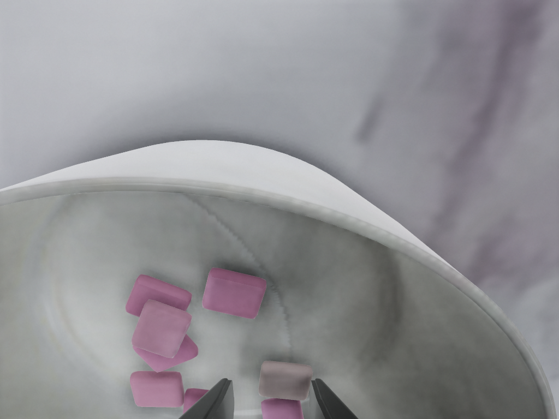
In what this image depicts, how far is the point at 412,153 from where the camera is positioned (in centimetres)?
9.9

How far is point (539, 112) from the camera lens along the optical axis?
9.4 centimetres

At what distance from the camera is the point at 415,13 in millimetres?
85

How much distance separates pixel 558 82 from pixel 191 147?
0.074m

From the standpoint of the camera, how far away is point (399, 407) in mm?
114

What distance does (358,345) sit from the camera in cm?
12.5

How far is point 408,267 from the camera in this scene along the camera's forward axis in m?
0.098

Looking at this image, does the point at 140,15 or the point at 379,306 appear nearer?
the point at 140,15

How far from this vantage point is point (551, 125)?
9.5cm

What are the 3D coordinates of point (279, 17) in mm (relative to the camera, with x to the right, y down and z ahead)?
(0, -37, 86)

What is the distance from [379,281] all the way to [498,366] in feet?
0.131

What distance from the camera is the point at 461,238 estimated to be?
4.30 inches

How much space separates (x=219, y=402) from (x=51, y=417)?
5.4 cm

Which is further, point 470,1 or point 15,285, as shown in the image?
point 15,285

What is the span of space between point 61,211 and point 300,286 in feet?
0.195

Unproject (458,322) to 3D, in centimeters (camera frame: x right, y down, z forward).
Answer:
(3.4, 2.1, 8.5)
